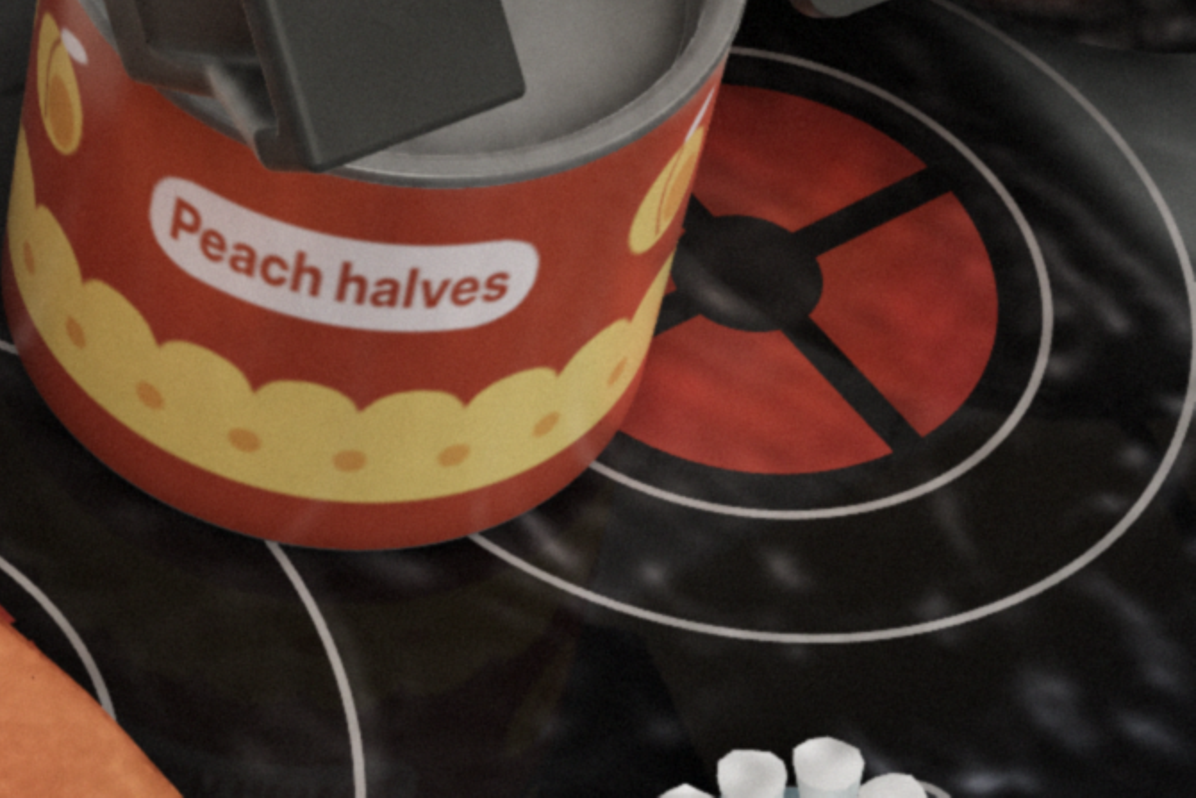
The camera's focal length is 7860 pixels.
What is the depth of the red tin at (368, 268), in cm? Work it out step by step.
Actual span ~ 6.2 cm
Endpoints: (9, 198), (655, 325)
Span in the image = sqrt((655 - 9)**2 + (325 - 198)**2) = 658 px
Distance = focal length * actual span / span in the image = 7860 * 6.2 / 658 = 74.1 cm
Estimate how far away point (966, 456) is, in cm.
76.3
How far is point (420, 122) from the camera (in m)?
0.624
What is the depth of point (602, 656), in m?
0.742
